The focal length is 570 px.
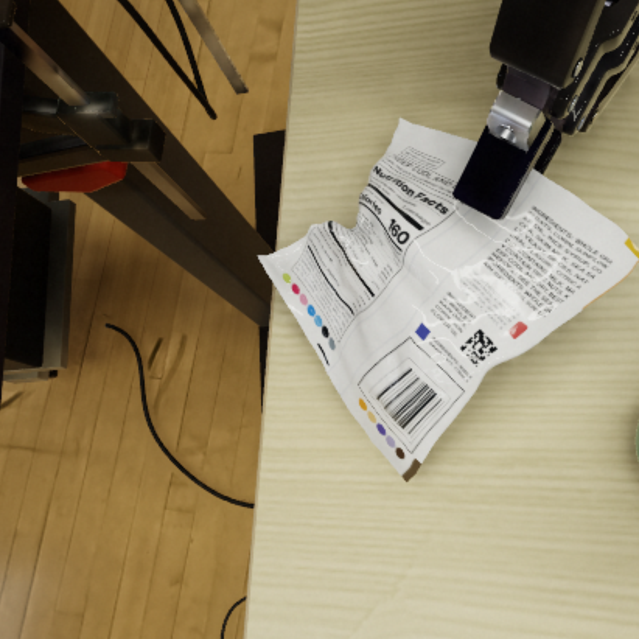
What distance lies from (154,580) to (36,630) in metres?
0.242

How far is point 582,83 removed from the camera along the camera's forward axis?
0.634 feet

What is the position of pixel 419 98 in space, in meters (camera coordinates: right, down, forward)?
(0.051, -0.108, 0.295)

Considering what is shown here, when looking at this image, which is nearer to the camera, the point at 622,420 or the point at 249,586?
the point at 622,420

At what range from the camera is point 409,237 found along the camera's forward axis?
0.225 m

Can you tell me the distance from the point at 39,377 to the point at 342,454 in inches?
37.49

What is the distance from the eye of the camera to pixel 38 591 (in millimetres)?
1054

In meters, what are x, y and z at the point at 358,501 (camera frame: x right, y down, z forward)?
(0.017, 0.080, 0.243)

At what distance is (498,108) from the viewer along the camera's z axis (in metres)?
0.198

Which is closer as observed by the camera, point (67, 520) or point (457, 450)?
point (457, 450)

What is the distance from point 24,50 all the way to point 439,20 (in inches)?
8.22

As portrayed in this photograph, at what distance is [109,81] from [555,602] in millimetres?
533

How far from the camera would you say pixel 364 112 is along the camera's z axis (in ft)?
0.989

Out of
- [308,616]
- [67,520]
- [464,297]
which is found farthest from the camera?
[67,520]

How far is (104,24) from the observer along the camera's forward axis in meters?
1.408

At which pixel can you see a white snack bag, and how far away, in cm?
(446, 285), 21.7 cm

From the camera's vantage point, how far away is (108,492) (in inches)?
42.23

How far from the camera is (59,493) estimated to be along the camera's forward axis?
110.0cm
